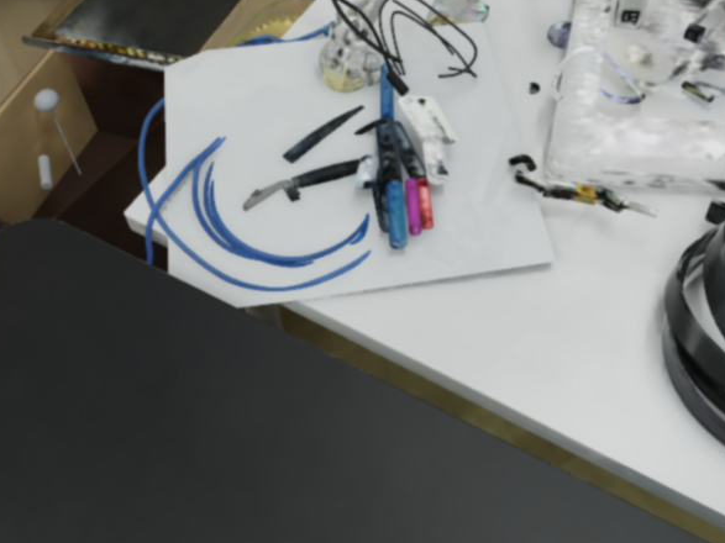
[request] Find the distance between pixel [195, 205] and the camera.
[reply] 77.1 cm.
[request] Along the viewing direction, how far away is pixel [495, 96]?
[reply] 81.7 cm.
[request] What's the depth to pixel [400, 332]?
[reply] 70.1 cm.
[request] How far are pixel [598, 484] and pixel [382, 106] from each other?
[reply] 83.4 cm.
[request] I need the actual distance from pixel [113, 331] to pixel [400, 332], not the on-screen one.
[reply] 24.1 cm.
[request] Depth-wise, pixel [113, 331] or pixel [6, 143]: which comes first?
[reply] Pixel [113, 331].
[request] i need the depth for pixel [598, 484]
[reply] 135.1 cm.
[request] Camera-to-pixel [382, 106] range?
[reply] 79.3 cm.
